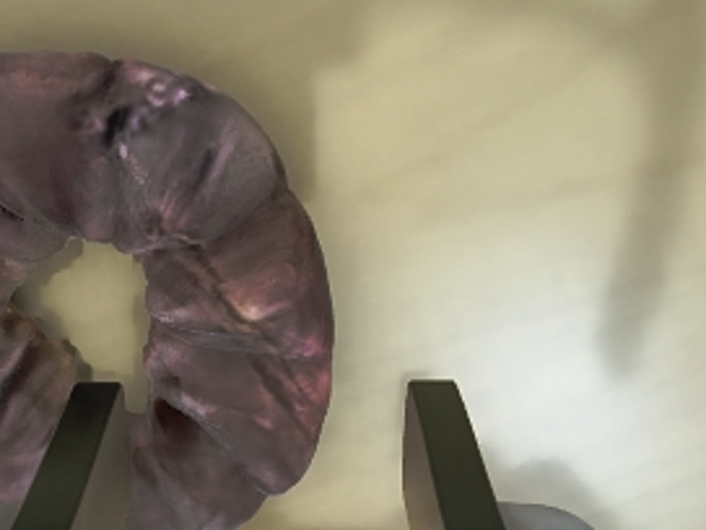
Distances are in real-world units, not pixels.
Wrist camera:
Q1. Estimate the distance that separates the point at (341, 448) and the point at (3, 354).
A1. About 0.078 meters.

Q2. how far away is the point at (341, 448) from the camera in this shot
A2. About 0.194 meters.

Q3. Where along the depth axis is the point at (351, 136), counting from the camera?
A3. About 0.167 meters.

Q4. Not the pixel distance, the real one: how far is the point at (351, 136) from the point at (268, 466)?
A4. About 0.070 meters.

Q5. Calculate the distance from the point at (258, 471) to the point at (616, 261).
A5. About 0.087 meters.

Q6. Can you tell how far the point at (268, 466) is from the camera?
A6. About 0.173 meters.

